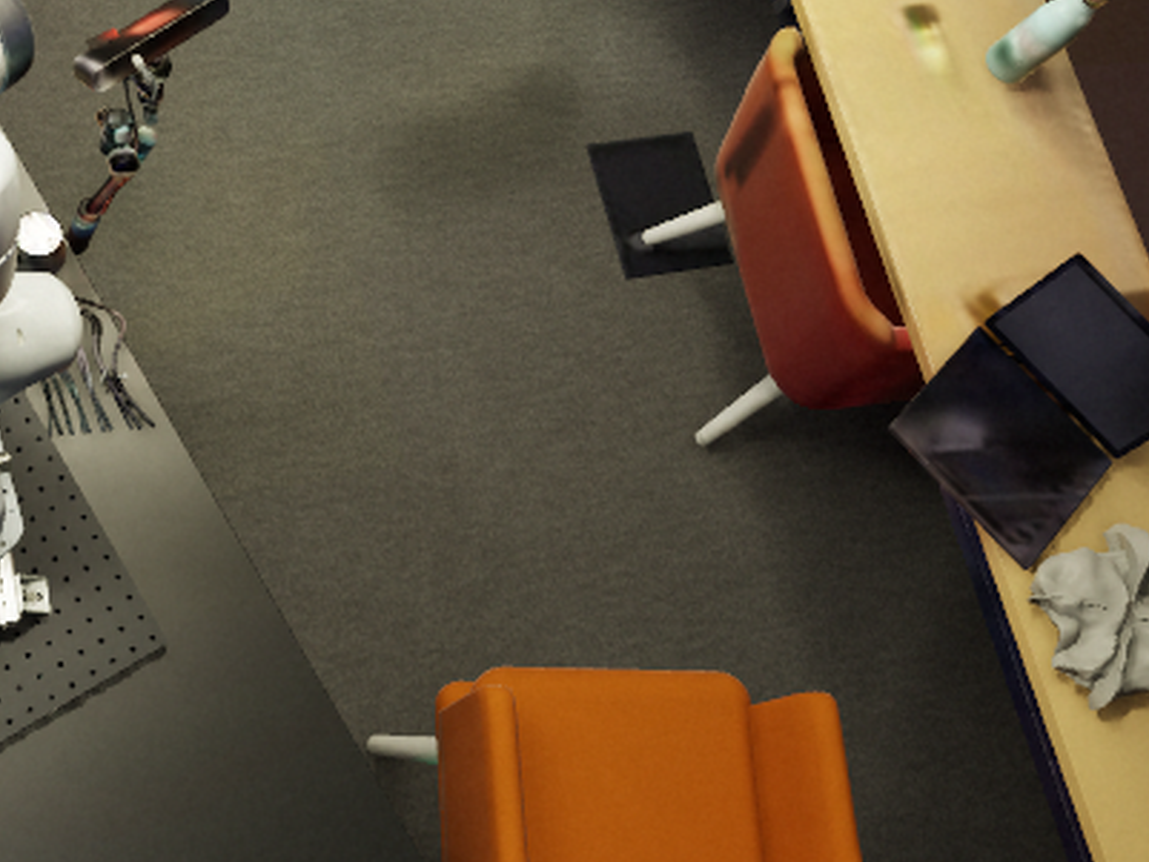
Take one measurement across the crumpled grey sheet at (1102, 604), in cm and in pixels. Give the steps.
True size: about 20.8 cm
Opposite edges: (1077, 550), (1146, 695)
Apparent size = sqrt((1146 - 1077)^2 + (695 - 550)^2) = 161 px
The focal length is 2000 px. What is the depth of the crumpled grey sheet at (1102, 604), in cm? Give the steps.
Depth = focal length * true size / apparent size = 2000 * 20.8 / 161 = 258.4 cm
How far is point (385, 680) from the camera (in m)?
3.195
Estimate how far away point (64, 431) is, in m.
2.264
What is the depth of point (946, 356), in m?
2.847
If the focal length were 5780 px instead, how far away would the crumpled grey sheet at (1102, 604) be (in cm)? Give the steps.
Depth = focal length * true size / apparent size = 5780 * 20.8 / 161 = 746.7 cm
